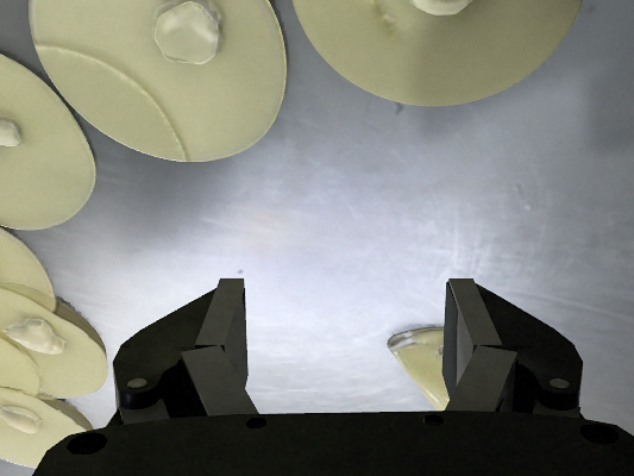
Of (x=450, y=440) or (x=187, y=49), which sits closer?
(x=450, y=440)

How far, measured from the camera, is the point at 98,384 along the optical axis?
1.319 feet

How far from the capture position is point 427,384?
1.142 ft

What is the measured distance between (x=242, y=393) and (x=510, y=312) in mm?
67

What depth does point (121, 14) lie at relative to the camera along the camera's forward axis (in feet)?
0.830

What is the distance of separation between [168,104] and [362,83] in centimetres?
7.0

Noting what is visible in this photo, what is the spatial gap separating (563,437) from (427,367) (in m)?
0.241

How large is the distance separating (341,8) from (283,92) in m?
0.037

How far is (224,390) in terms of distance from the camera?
141mm

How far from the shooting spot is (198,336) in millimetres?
166

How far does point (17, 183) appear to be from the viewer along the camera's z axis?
31.3 centimetres

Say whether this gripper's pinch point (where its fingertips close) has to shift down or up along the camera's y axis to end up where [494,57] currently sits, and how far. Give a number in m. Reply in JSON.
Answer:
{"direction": "up", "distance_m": 0.079}

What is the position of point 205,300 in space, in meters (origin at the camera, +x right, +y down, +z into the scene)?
(-0.027, 0.015, 0.184)

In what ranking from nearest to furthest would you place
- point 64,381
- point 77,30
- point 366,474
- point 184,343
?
point 366,474, point 184,343, point 77,30, point 64,381

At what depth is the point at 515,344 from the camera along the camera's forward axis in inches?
6.26

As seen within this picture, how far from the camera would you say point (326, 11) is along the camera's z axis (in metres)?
0.241

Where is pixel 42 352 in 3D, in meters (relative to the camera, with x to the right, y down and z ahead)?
(-0.138, 0.058, 0.390)

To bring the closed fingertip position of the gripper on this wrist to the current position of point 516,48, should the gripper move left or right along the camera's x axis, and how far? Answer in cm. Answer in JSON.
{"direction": "right", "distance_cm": 5.5}

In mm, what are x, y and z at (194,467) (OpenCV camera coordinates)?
(-15, 29, 98)

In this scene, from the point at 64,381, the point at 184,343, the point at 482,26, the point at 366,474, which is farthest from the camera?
the point at 64,381

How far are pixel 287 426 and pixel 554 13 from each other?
0.172 metres

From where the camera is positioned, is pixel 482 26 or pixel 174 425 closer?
pixel 174 425

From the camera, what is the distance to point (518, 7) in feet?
0.754

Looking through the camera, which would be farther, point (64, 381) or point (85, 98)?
point (64, 381)

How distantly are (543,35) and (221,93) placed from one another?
0.108 m

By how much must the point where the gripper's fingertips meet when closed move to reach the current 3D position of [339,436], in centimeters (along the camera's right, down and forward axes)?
(-0.4, 0.5, -9.5)

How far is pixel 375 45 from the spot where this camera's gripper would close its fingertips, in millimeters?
97
